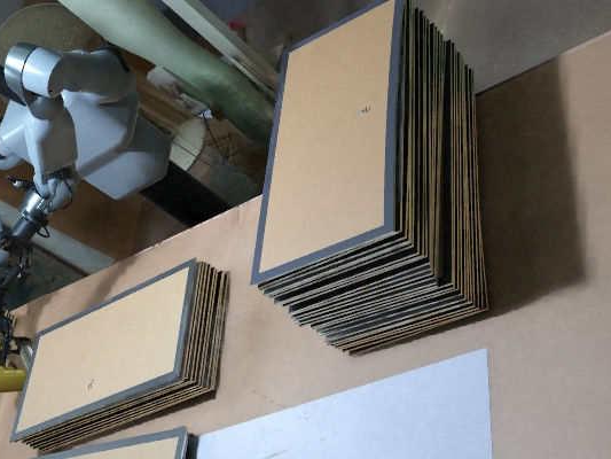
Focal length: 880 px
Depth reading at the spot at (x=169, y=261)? around 2.27 meters
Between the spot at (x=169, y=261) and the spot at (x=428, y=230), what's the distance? around 1.00 meters
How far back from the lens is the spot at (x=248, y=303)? around 1.97 meters
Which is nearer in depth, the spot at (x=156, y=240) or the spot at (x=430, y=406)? the spot at (x=430, y=406)
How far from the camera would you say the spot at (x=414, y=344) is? around 1.59 meters
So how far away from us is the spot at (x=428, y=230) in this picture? around 1.44 meters
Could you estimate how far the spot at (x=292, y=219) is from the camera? around 1.53 meters
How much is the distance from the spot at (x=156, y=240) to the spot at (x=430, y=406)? around 2.89 meters
